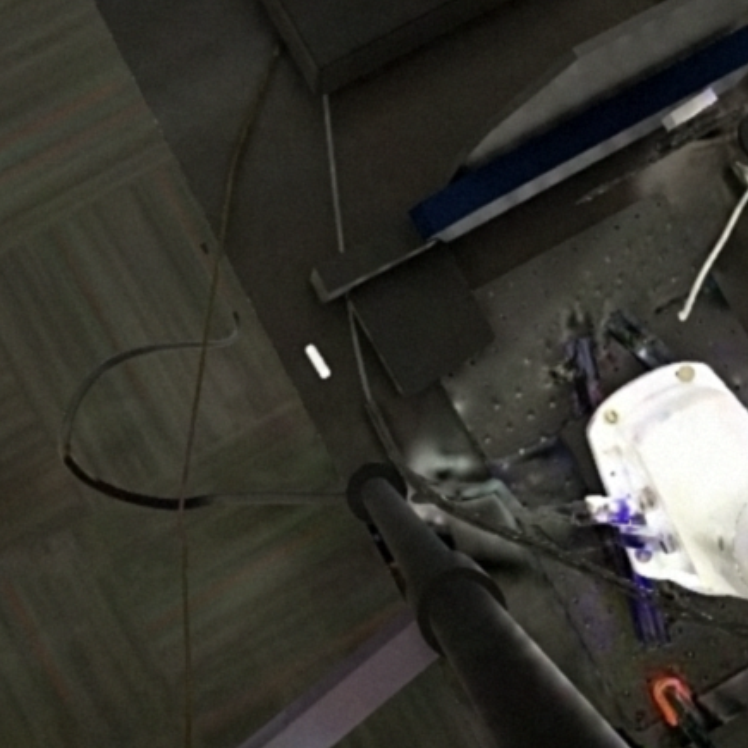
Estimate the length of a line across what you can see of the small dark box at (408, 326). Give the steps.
Physical span ≈ 11.1 cm
Edges: (373, 346), (472, 292)
Span in the image = √((472 − 373)² + (346 − 292)²) = 113 px
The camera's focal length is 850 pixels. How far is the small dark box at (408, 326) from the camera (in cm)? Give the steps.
Depth = focal length × physical span / span in the image = 850 × 11.1 / 113 = 83.5 cm
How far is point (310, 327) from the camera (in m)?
0.872
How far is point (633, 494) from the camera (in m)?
0.768
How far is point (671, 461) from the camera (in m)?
0.747
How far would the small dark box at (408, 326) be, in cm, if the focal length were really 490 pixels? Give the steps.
Depth = focal length × physical span / span in the image = 490 × 11.1 / 113 = 48.1 cm
